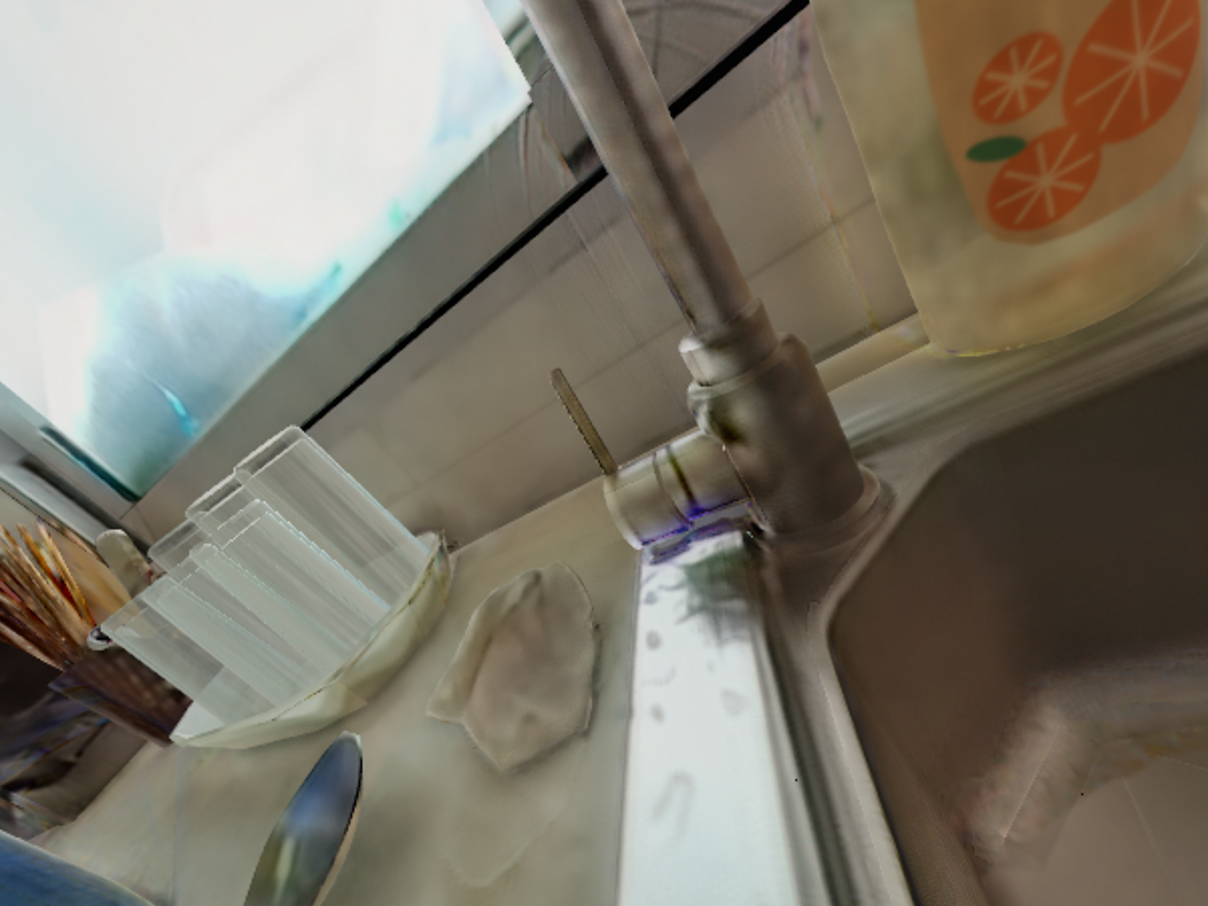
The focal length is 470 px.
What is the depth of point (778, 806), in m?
0.125
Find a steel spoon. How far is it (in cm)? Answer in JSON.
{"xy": [274, 894], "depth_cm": 18.8}
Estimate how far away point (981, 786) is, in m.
0.232
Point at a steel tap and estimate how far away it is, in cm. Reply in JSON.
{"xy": [792, 508], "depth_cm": 18.3}
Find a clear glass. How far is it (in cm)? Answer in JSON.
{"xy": [282, 584], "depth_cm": 29.4}
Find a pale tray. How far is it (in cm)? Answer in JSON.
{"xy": [381, 659], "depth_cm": 30.8}
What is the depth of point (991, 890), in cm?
20.9
